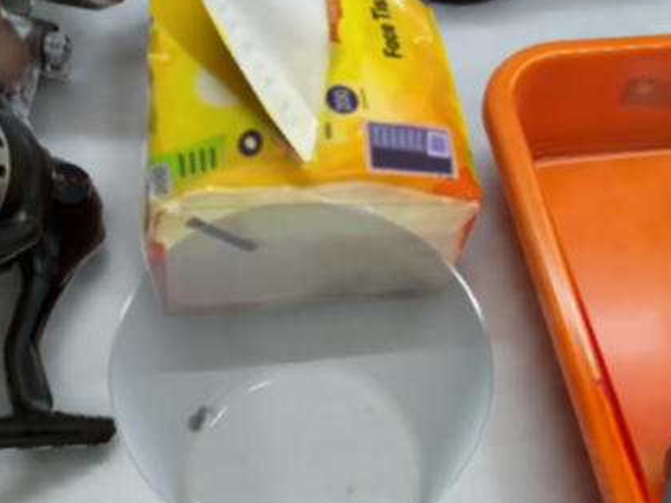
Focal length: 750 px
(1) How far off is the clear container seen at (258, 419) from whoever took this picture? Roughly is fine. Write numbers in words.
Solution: Twenty-five centimetres
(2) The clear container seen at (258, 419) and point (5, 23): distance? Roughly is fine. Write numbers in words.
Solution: Seventeen centimetres
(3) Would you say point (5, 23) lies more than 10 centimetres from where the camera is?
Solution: Yep
